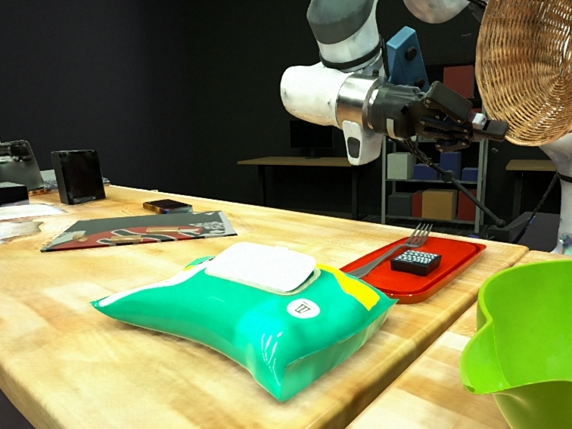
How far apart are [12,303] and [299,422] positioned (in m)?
0.38

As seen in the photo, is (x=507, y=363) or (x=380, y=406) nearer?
(x=507, y=363)

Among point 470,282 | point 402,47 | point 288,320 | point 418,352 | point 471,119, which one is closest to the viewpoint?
point 288,320

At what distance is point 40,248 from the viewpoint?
0.72m

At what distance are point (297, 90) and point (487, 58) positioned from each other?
27.3 centimetres

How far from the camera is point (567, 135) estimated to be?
690mm

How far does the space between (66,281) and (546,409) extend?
54.3cm

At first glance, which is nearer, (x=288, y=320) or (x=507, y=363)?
(x=507, y=363)

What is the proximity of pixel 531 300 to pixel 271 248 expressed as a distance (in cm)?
23.2

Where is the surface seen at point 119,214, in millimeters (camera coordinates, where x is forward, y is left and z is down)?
(974, 368, 1)

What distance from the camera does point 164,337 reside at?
1.299 feet

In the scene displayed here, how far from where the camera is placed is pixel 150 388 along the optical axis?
1.049 feet

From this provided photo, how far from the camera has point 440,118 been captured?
22.17 inches

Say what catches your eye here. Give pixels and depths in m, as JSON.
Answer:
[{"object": "small black packet", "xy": [421, 265], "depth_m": 0.478}, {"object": "silver fork", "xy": [364, 268], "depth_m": 0.507}, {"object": "black box", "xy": [76, 169], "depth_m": 1.108}]

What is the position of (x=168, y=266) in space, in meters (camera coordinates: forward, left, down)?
(0.597, 0.160, 0.072)

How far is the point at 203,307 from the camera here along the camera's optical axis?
1.197ft

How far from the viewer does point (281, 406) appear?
29.1 cm

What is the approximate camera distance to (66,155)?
1082 millimetres
